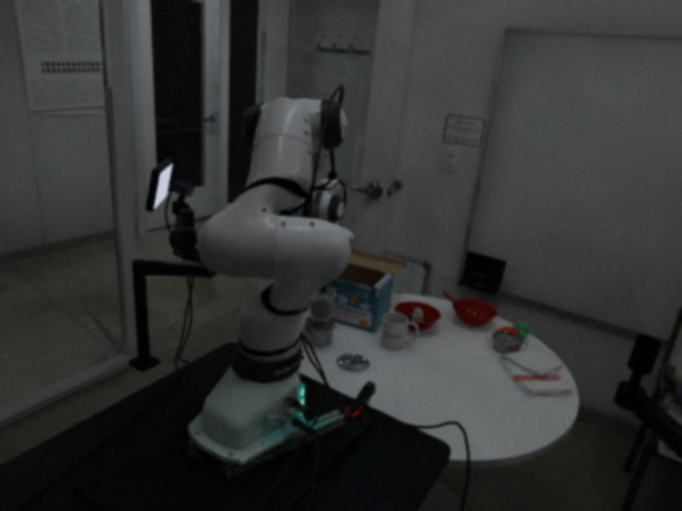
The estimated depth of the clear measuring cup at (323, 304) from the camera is 1.5 m.
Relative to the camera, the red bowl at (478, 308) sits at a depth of 1.8 m.
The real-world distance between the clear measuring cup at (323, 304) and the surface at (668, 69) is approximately 1.7 m.
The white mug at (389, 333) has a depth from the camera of 1.5 m.
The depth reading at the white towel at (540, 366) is 1.5 m.
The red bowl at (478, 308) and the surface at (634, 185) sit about 0.9 m from each other.
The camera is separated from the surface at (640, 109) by 2.0 m.
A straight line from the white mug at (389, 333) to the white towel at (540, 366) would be 0.5 m long.
